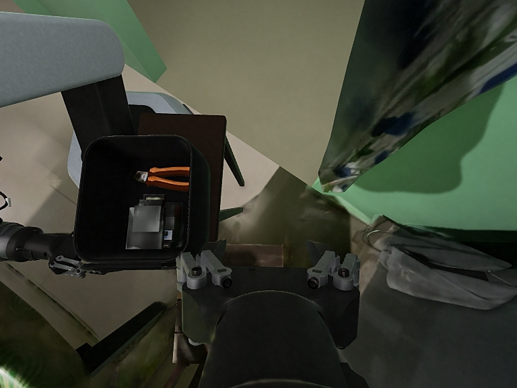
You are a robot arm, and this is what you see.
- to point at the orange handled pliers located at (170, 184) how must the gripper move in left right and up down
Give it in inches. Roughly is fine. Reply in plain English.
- 7 inches to the left and 2 inches up, then it's aligned.
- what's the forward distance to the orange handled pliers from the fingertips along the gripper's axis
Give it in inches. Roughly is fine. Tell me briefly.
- About 7 inches along the axis.
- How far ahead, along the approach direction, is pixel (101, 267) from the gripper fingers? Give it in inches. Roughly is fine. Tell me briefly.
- Pixel (101, 267): 2 inches.
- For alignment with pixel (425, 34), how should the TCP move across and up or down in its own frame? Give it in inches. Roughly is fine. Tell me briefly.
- It's 6 inches to the right and 8 inches up.
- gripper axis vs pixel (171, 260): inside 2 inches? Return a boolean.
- false
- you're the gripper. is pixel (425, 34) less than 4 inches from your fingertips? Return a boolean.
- false
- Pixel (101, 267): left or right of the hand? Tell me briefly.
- Left, that's it.
